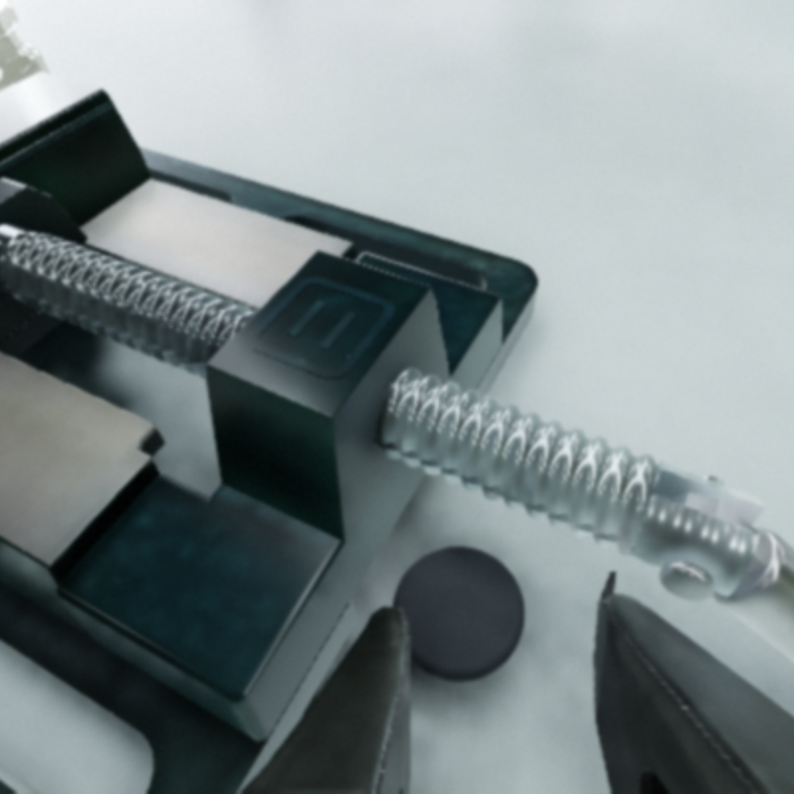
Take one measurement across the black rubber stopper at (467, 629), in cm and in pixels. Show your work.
Real size ≈ 1.9 cm
Edge pixels: (440, 548), (483, 676)
Apparent size = sqrt((483 - 440)^2 + (676 - 548)^2) = 135 px
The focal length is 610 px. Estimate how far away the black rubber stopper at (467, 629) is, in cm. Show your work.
Depth = focal length * real size / apparent size = 610 * 1.9 / 135 = 8.6 cm
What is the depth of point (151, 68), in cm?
23.1
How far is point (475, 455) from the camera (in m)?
0.076
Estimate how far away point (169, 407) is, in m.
0.129
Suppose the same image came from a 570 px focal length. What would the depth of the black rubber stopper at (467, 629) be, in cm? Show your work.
Depth = focal length * real size / apparent size = 570 * 1.9 / 135 = 8.0 cm
